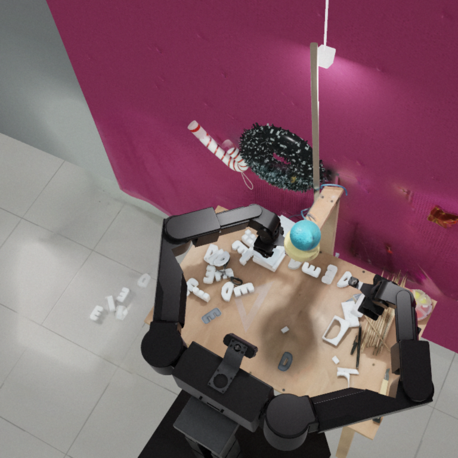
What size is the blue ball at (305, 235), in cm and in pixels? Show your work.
Real size ≈ 8.9 cm
Edges: (305, 220), (305, 251)
Apparent size = 251 − 220 = 31 px
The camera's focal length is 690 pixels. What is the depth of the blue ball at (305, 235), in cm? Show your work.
Distance = focal length × real size ÷ apparent size = 690 × 8.9 ÷ 31 = 198.1 cm
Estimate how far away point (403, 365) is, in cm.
188.0
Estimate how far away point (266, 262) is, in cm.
239.4
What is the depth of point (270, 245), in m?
2.26
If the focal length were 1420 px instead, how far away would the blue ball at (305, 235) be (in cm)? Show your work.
Distance = focal length × real size ÷ apparent size = 1420 × 8.9 ÷ 31 = 407.7 cm
